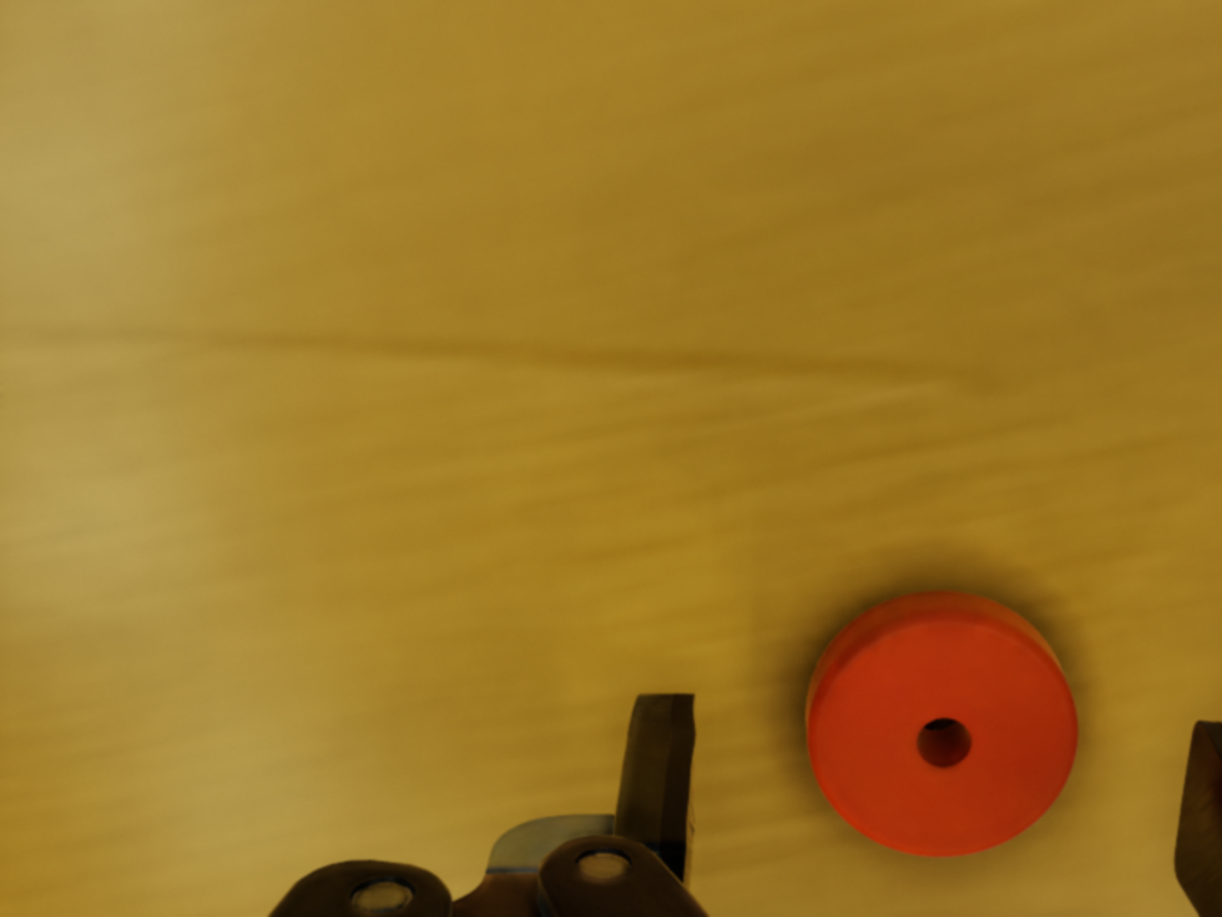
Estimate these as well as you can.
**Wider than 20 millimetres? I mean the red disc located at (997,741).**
yes

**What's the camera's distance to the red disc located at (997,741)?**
about 179 millimetres

